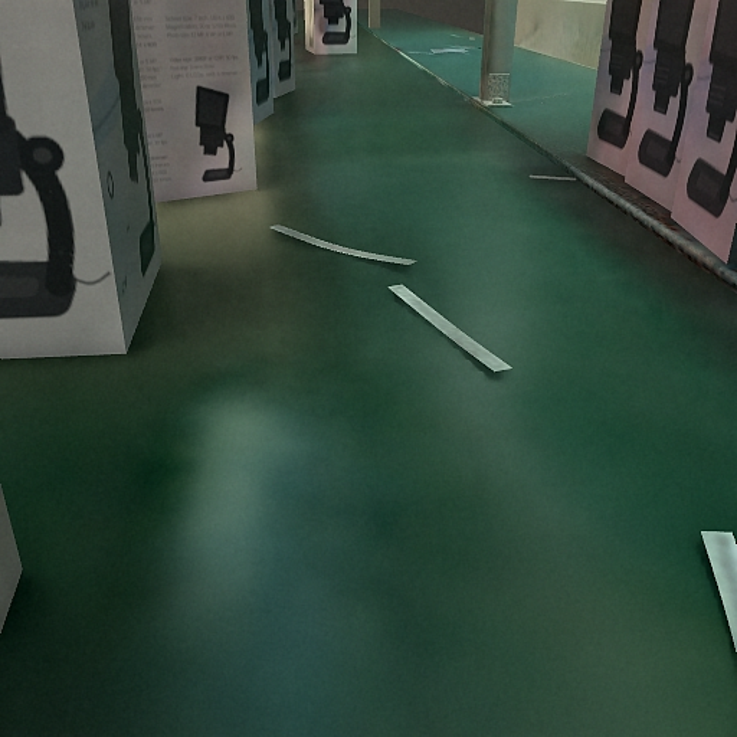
[request] I'm checking: the loose strip located at column 487, row 360 further than 0.18m from the camera?
[reply] Yes.
[request] Give an estimate of the distance between the loose strip located at column 487, row 360 and the spot at pixel column 261, row 52. Answer in a sentence.
[reply] It's about 0.77m.
[request] Looking at this photo, what's the depth of the spot at pixel column 261, row 52? Answer in a sentence.
[reply] The camera is 1.01m from the spot at pixel column 261, row 52.
[request] What's the camera's distance to the spot at pixel column 628, row 89? Tell me briefly.
[reply] 0.70m.
[request] Need depth of the spot at pixel column 726, row 261 from the camera. Tell me briefly.
[reply] About 0.50m.
[request] How far off is the spot at pixel column 88, row 246 from the spot at pixel column 75, row 278? Answer in a sentence.
[reply] That's roughly 0.02m.
